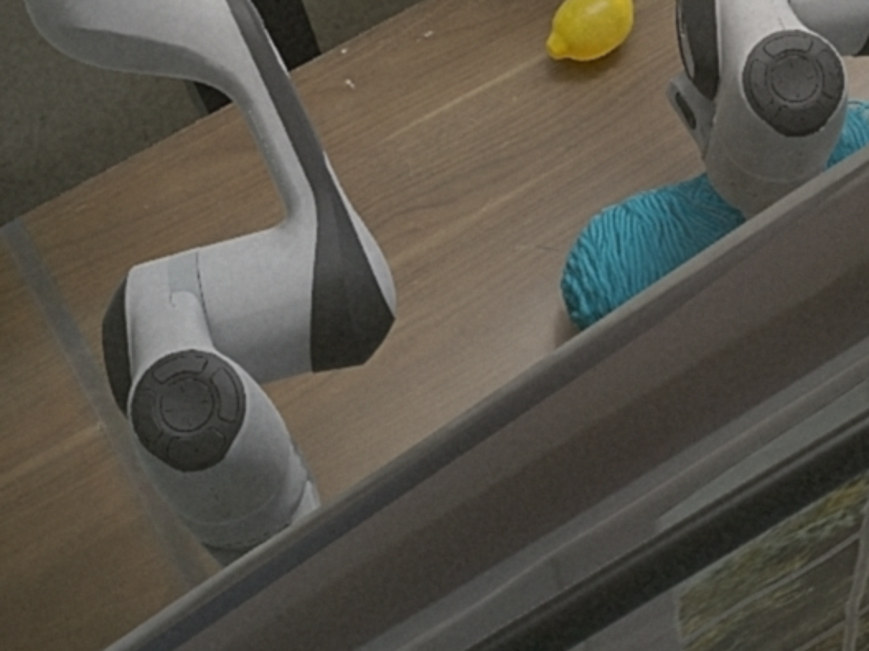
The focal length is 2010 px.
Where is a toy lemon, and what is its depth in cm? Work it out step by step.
Position in the image: (589, 12)
Edges: (552, 23), (631, 23)
Size in pixels = 631 - 552 = 79 px
Actual size ≈ 6.9 cm
Depth = focal length · actual size / size in pixels = 2010 · 6.9 / 79 = 175.6 cm
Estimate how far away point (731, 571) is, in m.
0.970
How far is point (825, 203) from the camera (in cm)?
70.9
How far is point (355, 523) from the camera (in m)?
0.679
